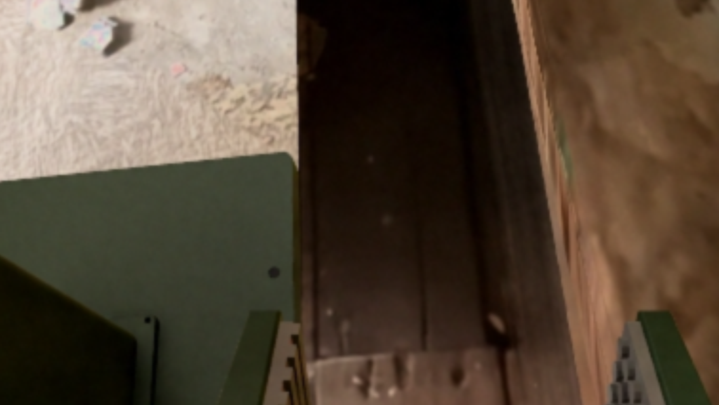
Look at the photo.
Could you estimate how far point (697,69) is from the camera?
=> 25.7 cm
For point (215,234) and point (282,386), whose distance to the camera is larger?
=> Point (215,234)
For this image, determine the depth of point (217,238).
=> 88.0 cm
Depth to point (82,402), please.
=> 70.6 cm
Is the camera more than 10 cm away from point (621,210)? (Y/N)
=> Y
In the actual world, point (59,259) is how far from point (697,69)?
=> 78.6 cm
